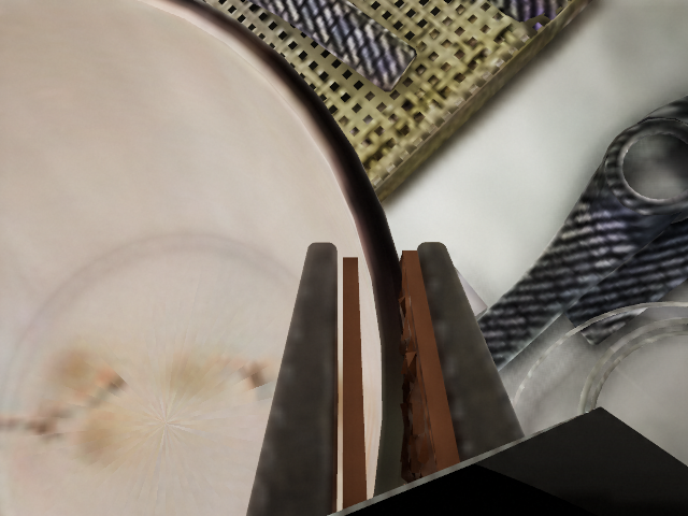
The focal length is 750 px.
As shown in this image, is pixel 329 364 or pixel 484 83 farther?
pixel 484 83

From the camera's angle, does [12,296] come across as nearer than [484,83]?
Yes

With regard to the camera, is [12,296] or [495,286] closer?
[12,296]

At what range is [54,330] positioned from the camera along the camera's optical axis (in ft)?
0.643

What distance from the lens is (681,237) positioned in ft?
0.867

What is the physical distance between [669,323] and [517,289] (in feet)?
0.171

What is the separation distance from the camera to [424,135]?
0.946 ft

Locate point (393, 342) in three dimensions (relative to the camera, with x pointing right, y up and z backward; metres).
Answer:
(0.006, -0.011, -0.095)

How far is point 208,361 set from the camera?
0.183 metres

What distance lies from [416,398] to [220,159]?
0.098m

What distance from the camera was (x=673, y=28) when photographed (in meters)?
0.287

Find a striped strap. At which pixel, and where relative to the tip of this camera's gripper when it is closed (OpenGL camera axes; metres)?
[380,65], offset (0.010, 0.085, -0.185)

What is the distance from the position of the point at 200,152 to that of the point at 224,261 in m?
0.035

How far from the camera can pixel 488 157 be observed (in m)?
0.293

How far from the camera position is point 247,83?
0.122 meters

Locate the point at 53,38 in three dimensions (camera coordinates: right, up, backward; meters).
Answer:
(-0.054, 0.041, -0.140)

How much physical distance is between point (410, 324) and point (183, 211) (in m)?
0.110

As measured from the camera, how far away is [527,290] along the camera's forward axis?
0.894 ft
